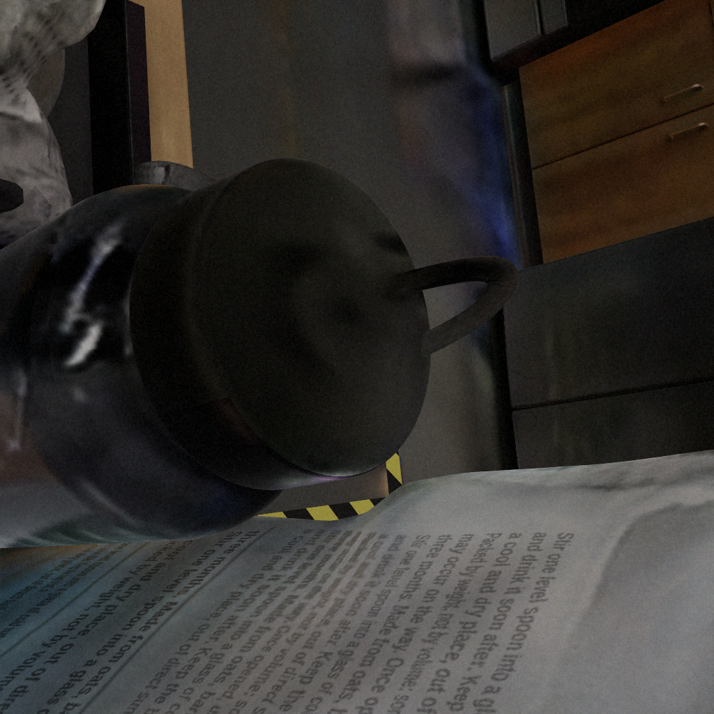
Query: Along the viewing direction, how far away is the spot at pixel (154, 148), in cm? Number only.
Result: 40.9
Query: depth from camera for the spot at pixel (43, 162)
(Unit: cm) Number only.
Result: 24.7
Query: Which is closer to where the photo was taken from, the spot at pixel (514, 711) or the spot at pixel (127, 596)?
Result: spot at pixel (514, 711)
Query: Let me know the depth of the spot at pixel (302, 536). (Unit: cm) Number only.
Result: 28.9
